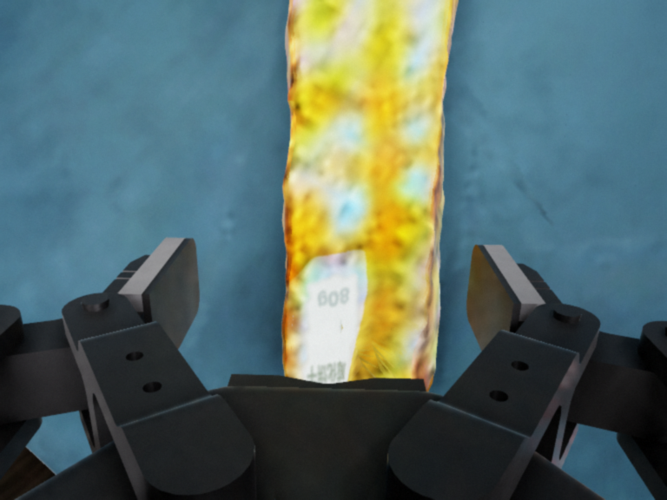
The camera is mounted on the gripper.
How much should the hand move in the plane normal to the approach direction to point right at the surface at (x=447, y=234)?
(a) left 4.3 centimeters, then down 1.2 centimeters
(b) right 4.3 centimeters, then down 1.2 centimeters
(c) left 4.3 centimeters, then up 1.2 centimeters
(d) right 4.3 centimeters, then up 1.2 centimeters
b
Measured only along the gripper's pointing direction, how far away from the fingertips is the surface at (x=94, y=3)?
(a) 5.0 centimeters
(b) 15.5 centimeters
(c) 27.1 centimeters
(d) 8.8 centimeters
d
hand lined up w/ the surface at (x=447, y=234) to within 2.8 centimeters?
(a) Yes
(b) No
b
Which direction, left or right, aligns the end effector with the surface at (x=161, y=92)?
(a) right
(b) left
b
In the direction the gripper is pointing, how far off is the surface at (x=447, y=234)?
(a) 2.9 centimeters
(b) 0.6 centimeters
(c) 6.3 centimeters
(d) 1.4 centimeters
c
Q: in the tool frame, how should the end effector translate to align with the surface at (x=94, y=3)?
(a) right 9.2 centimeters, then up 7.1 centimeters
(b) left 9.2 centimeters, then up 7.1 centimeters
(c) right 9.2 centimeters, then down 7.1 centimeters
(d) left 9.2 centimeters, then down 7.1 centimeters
b
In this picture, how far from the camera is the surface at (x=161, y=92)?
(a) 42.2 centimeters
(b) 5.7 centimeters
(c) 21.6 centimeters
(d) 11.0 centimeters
c
